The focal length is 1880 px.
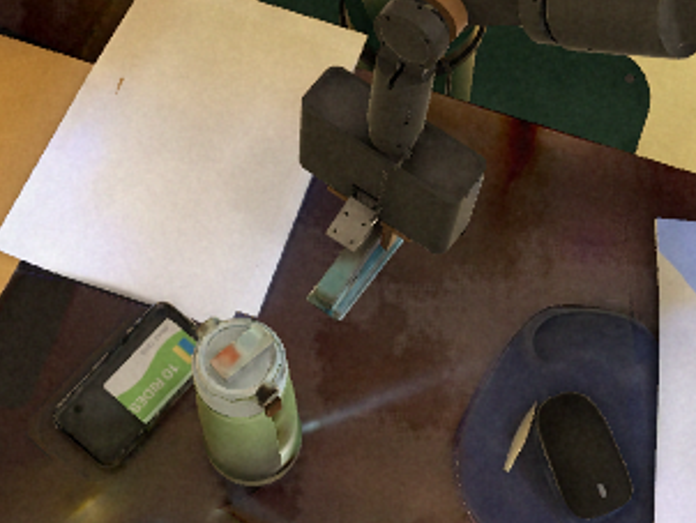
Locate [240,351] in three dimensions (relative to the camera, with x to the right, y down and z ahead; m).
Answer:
(-0.080, 0.067, 1.402)

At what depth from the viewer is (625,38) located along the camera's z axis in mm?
1156

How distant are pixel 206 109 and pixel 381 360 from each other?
11.44 inches

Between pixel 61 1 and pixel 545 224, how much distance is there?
50.5 centimetres

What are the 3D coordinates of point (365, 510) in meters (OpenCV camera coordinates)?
(0.015, 0.211, 1.600)

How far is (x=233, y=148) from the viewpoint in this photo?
1719mm

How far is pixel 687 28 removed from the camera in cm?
113.6

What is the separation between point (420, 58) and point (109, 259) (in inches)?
19.93

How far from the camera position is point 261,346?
140.3 centimetres

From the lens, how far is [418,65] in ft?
4.206

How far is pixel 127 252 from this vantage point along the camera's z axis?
1.684m

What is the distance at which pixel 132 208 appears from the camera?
1.698 m

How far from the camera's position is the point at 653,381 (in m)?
1.634
